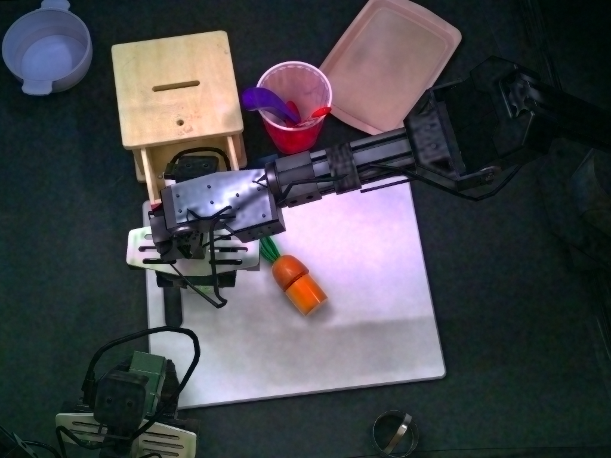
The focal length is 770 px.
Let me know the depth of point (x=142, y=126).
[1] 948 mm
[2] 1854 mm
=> 1
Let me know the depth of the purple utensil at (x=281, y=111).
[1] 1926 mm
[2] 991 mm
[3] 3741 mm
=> 2
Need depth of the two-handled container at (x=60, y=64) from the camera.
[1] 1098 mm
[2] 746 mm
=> 1
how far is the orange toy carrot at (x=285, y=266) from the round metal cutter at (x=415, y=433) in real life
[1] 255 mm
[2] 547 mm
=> 1
